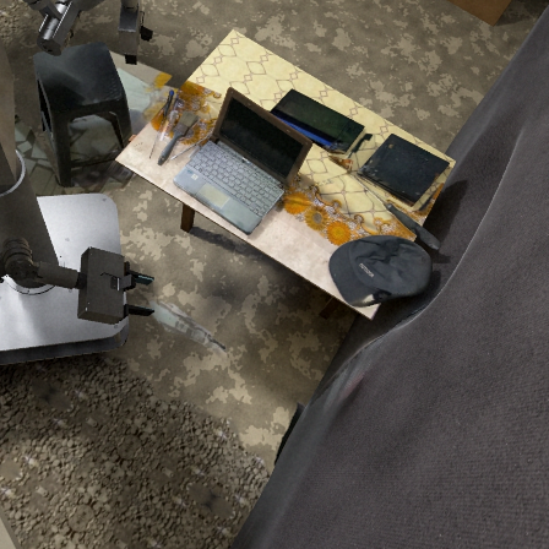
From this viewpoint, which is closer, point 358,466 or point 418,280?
point 358,466

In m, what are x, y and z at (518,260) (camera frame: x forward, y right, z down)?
(1.042, 0.431, -0.025)

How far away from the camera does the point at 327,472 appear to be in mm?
1263

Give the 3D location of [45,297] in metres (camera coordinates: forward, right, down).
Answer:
(1.899, -0.746, 0.073)

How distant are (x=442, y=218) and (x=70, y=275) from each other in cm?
119.5

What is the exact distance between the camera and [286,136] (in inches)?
60.60

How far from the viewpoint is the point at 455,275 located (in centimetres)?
129.9

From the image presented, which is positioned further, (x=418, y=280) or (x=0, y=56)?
(x=418, y=280)

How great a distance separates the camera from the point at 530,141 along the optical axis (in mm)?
1401

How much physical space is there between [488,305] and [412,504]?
14.76 inches

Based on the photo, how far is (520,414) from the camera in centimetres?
76.2

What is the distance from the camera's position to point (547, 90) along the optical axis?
5.062 feet

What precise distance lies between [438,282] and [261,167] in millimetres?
597

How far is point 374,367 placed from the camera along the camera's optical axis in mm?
1425

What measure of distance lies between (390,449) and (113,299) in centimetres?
63.1

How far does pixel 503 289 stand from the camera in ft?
3.384
